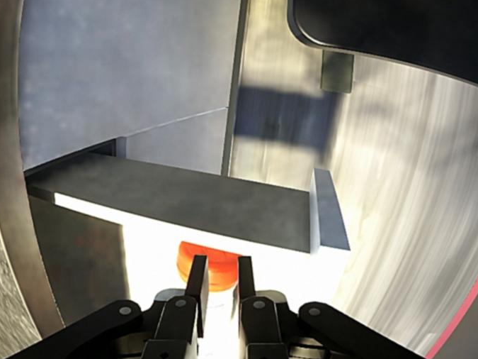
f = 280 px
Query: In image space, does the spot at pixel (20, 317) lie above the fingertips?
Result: no
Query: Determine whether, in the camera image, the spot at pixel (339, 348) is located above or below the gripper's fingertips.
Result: below
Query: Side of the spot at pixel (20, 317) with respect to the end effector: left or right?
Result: left
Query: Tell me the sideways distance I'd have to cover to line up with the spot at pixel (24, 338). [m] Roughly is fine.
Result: left 0.24m
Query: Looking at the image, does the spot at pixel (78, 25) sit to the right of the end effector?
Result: no
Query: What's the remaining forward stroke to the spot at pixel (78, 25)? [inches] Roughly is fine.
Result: 5in
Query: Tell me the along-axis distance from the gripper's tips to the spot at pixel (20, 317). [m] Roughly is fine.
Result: 0.05m
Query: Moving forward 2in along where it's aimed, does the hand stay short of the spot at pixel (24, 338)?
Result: yes
